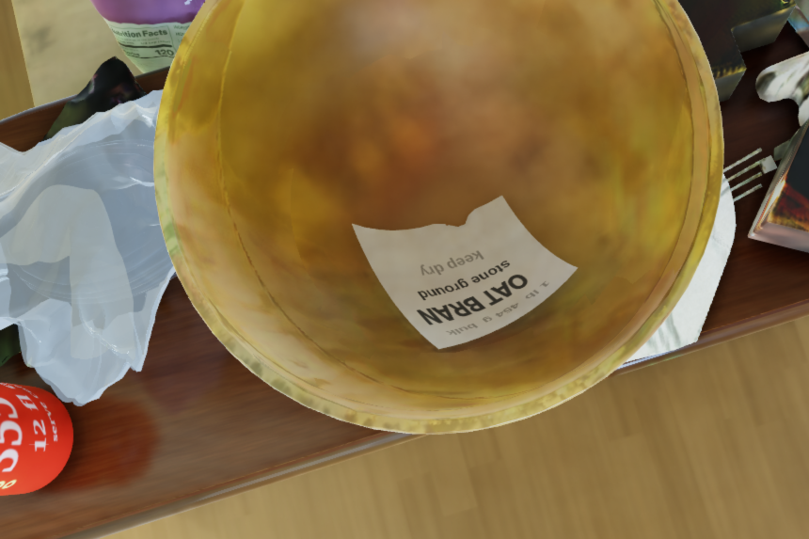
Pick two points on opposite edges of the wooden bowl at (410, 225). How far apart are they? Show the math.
Real size ≈ 27.8 cm
Edges: (155, 190), (720, 190)
Size in the image = 720 - 155 = 565 px
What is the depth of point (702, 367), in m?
1.606
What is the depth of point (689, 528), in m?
1.565
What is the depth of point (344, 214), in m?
0.563
